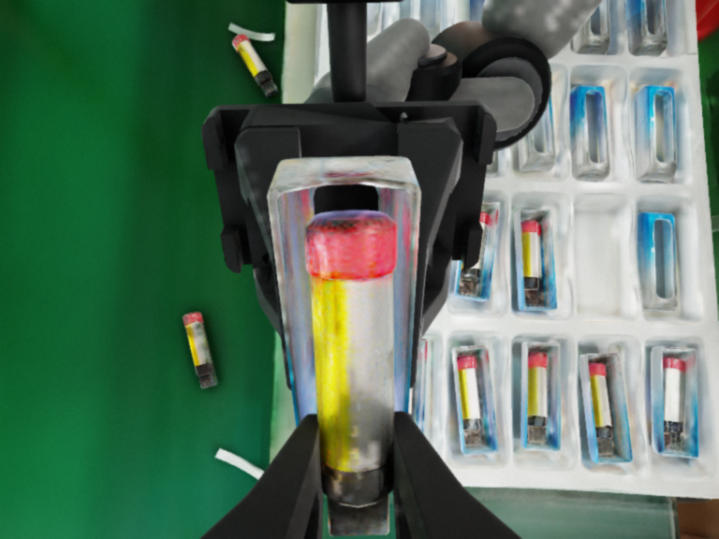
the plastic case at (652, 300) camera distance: 41.3 centimetres.
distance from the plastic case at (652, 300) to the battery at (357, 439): 38.7 centimetres.
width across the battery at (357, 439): 1.5 centimetres.
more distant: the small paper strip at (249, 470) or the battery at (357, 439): The small paper strip.
